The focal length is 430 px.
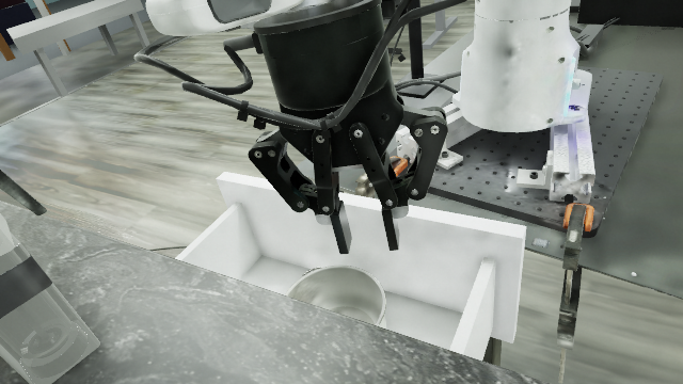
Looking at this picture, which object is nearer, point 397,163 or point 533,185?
point 533,185

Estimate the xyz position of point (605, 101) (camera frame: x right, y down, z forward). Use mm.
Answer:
(430, -147, 706)

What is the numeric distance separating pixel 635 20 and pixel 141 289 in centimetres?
111.9

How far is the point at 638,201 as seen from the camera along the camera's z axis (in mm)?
532

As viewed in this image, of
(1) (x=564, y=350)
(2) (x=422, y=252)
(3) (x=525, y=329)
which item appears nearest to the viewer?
(2) (x=422, y=252)

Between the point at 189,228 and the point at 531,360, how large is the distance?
56.65 inches

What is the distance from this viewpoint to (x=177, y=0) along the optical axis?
0.614 ft

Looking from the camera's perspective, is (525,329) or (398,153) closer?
(398,153)

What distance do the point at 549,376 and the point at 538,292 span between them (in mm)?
280

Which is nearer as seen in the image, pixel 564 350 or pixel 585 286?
pixel 564 350

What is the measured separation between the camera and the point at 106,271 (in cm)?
40.2

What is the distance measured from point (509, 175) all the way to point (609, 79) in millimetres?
345

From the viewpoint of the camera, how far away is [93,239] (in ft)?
1.470

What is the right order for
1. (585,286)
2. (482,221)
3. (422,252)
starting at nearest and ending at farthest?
1. (482,221)
2. (422,252)
3. (585,286)

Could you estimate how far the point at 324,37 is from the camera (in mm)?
229

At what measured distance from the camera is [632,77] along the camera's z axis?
2.483 feet

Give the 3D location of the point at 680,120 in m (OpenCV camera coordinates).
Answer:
(0.512, -0.109, 0.655)

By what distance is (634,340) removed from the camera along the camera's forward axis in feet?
3.816

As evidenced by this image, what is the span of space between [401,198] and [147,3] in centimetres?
19.3

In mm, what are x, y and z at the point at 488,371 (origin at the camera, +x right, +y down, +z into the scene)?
(89, 109, 262)

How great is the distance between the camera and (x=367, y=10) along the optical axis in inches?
9.15

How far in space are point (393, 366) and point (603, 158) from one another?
1.565 ft

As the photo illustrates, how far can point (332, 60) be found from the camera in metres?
0.234
